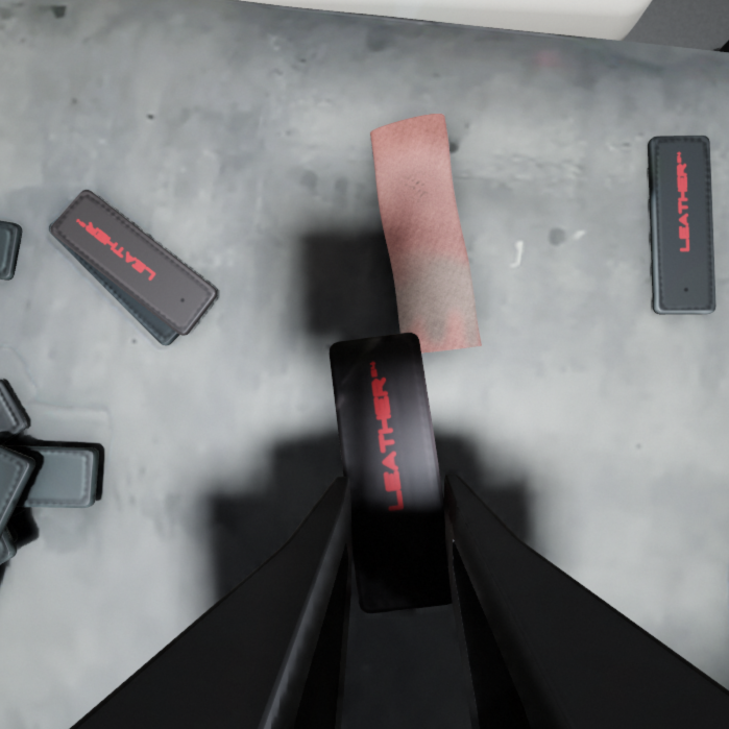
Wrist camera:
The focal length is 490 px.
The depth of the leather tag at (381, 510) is 11.5 cm.
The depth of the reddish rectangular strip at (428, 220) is 17.9 cm.
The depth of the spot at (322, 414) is 18.2 cm.
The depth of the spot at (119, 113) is 19.2 cm.
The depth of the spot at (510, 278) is 18.3 cm.
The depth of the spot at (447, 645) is 17.5 cm.
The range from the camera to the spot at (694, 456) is 17.7 cm.
